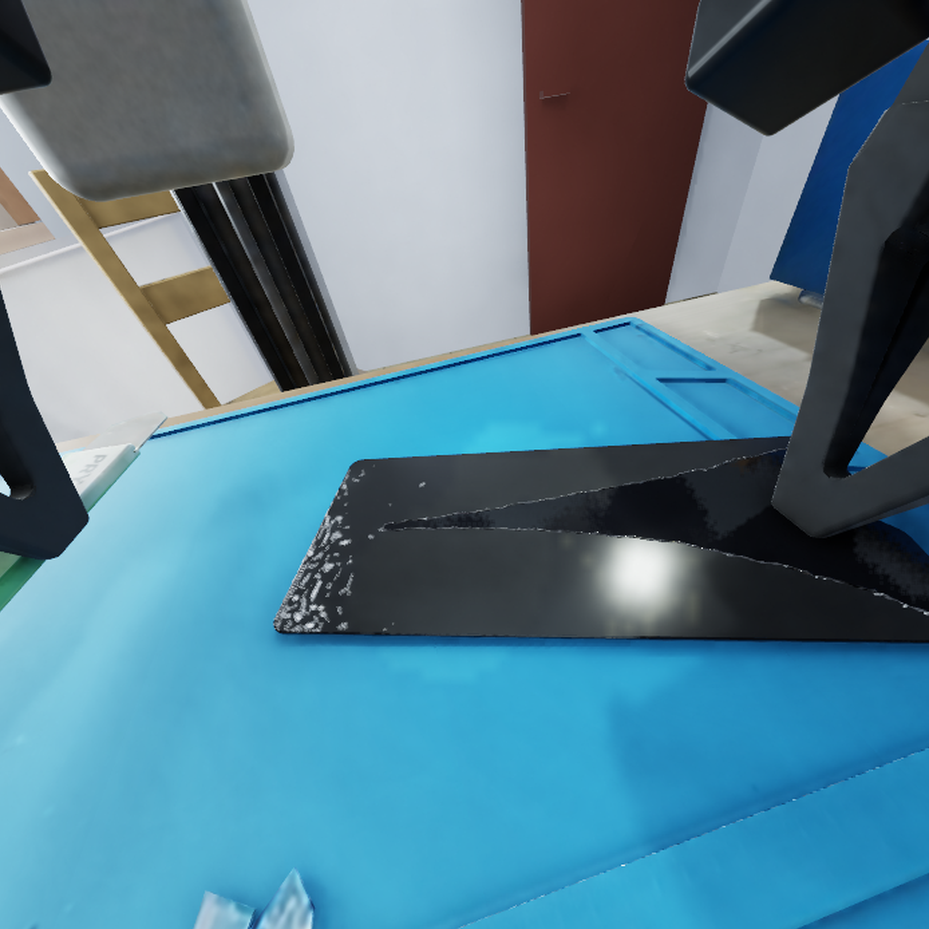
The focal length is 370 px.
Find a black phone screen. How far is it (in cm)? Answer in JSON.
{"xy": [529, 520], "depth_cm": 11.1}
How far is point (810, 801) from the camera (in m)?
0.06
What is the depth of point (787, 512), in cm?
9.8
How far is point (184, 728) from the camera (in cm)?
8.4
